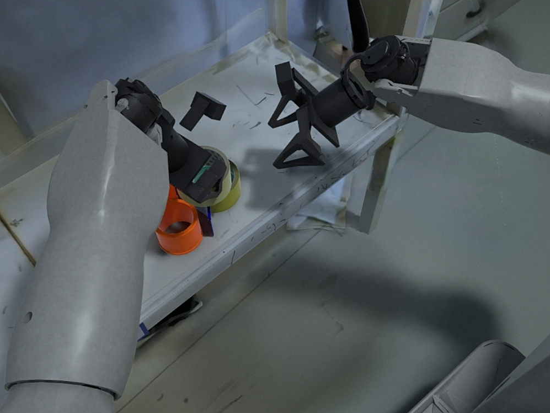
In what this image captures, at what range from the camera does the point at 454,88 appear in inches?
26.28

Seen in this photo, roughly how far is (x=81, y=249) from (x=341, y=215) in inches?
40.22

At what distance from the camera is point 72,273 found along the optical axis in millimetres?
435

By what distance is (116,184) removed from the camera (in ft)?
1.600

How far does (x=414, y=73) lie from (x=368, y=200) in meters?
0.602

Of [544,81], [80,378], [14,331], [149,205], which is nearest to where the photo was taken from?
[80,378]

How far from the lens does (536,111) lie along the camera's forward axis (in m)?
0.668

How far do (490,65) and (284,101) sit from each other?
306 millimetres

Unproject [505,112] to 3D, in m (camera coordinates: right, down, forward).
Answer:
(0.308, -0.125, 0.677)

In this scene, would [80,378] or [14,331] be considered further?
[14,331]

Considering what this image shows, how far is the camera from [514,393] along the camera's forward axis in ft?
1.284

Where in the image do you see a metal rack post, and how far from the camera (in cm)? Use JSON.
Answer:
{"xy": [380, 187], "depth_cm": 121.4}

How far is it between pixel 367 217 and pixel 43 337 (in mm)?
1034

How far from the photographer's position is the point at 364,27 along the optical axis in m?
1.585

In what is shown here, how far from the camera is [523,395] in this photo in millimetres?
381

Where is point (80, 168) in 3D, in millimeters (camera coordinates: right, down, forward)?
(-194, -38, 505)

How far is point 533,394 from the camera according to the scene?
36.9 cm
